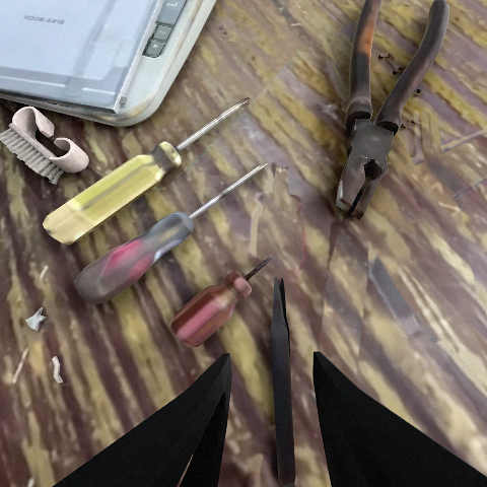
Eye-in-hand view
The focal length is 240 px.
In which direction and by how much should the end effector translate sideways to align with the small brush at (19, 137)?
18.3 centimeters to the left.
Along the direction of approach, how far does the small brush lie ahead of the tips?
Roughly 10.3 centimeters.
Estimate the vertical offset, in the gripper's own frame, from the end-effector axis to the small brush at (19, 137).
10.5 centimeters up.
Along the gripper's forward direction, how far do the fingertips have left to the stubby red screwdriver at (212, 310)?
Roughly 3.0 centimeters.
